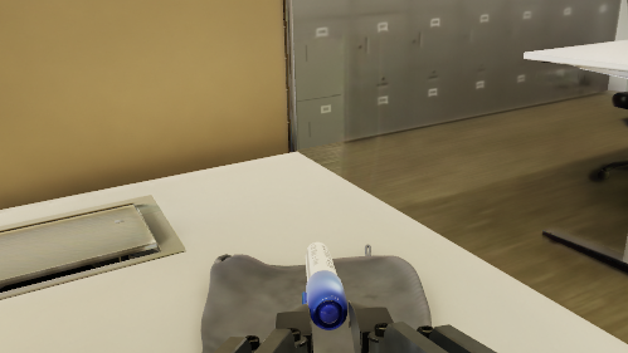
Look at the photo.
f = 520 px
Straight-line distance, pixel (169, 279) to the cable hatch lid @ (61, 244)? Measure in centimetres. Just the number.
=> 12.1
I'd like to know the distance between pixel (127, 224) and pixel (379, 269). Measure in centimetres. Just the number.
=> 24.2
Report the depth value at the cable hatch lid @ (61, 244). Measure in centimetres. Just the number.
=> 44.4
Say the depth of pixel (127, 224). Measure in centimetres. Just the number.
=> 47.7
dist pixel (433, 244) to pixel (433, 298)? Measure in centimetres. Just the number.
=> 7.9
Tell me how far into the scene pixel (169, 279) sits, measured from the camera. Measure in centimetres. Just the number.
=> 39.1
